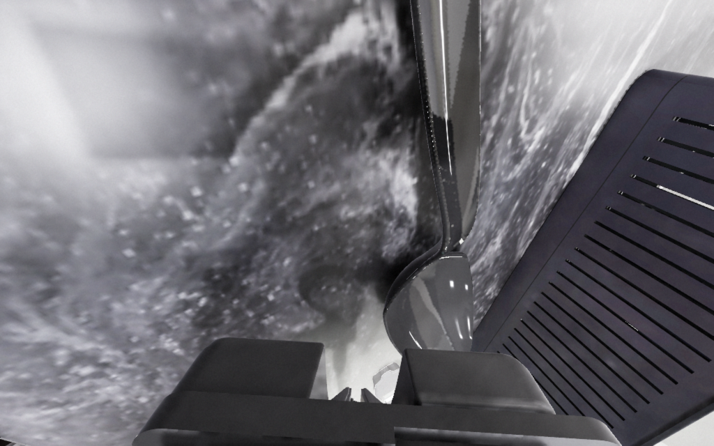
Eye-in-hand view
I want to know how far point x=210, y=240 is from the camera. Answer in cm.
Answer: 9.1 centimetres
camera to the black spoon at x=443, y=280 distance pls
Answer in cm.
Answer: 16.4 centimetres
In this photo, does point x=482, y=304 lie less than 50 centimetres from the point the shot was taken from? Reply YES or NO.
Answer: YES
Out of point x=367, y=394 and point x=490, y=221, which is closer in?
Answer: Point x=367, y=394
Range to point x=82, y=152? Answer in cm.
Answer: 6.4 centimetres
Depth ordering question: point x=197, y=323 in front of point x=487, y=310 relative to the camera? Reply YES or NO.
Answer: YES
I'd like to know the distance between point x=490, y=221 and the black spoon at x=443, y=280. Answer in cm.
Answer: 4.3 centimetres
